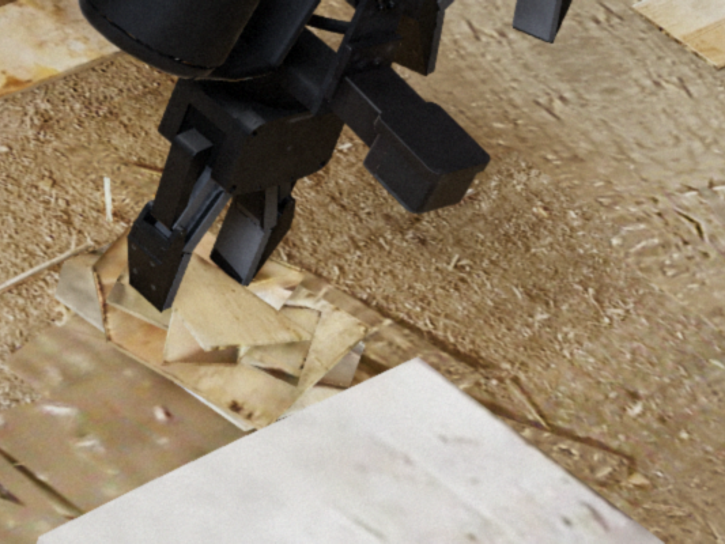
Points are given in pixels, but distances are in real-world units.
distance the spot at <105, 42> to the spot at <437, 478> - 42 centimetres
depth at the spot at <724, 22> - 235 centimetres
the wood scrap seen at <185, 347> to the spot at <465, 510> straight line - 17 centimetres
